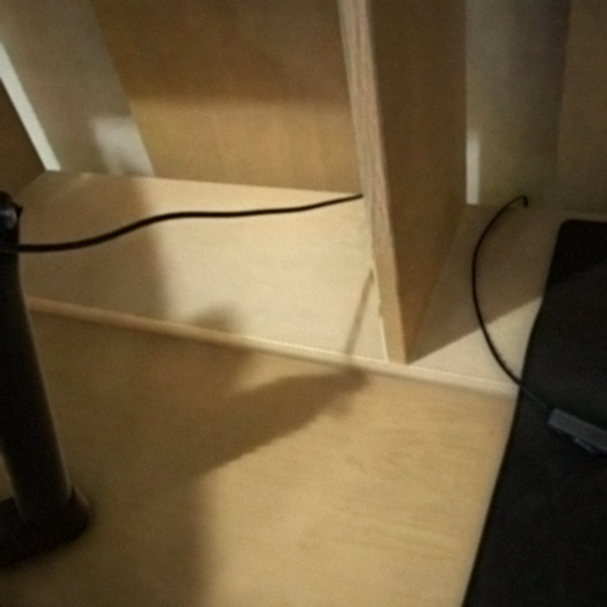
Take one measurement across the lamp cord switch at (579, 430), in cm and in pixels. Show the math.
Physical size ~ 1.8 cm
Edge pixels: (575, 441), (585, 420)
Size in pixels = sqrt((585 - 575)**2 + (441 - 420)**2) = 23 px
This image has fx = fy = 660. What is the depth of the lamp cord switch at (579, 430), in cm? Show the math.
Distance = focal length * physical size / size in pixels = 660 * 1.8 / 23 = 51.7 cm
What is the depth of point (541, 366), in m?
0.520
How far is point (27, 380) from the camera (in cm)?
41.3
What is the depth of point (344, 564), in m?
0.464
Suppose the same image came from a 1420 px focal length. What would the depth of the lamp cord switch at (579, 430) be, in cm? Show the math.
Distance = focal length * physical size / size in pixels = 1420 * 1.8 / 23 = 111.1 cm
